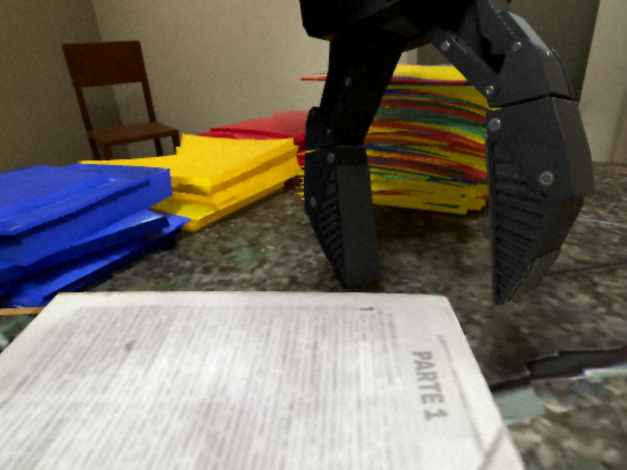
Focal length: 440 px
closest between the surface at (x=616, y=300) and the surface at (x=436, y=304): The surface at (x=436, y=304).
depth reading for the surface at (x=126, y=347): 19.5 centimetres.
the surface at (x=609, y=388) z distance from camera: 20.3 centimetres.
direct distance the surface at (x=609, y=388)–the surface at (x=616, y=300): 8.5 centimetres.
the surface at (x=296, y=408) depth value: 16.0 centimetres.
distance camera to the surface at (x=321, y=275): 31.6 centimetres.
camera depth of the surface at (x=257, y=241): 37.5 centimetres.
